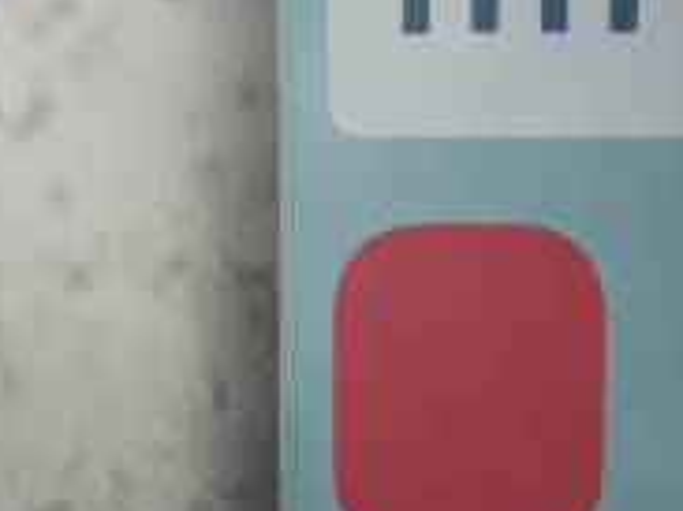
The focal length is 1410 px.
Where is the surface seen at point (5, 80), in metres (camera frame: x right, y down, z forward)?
(-0.023, -0.012, 0.100)

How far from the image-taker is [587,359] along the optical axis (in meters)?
0.082

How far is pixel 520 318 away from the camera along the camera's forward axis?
8.3 cm

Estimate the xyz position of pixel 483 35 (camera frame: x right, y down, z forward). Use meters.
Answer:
(0.008, -0.013, 0.083)

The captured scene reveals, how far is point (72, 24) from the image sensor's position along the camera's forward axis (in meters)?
0.100

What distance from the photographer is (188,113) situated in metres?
0.099

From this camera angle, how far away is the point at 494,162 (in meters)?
0.083

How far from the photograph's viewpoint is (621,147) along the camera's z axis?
0.271 ft

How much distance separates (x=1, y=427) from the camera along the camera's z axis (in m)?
0.100

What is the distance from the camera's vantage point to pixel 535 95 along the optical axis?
83 millimetres

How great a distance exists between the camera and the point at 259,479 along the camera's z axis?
98 millimetres
